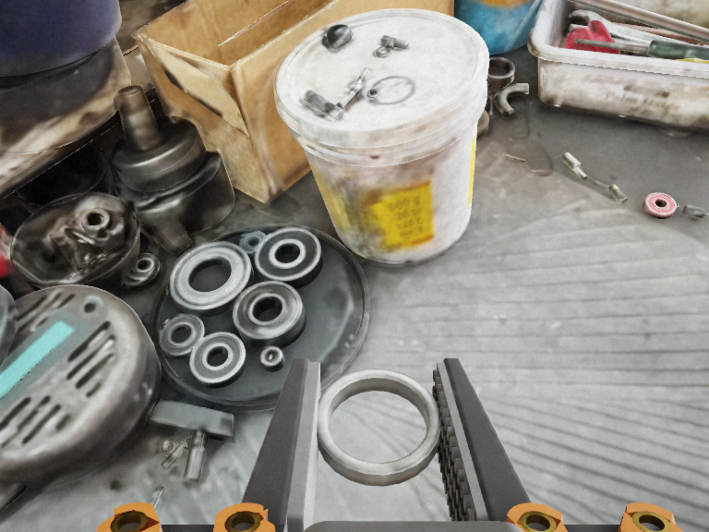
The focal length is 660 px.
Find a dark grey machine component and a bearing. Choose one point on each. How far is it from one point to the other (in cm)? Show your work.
Dark grey machine component: pixel (184, 199), depth ≈ 40.4 cm
Bearing: pixel (249, 313), depth ≈ 36.5 cm
Offset in the image plane ≈ 8.2 cm
Depth offset = 40.4 - 36.5 = 3.9 cm
Distance = √(offset in the image plane² + depth offset²) = √(8.2² + 3.9²) = 9.1 cm
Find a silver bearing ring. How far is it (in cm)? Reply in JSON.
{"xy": [325, 440], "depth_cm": 16.1}
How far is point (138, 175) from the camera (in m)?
0.397
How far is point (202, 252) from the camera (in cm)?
39.7
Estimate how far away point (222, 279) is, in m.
0.396
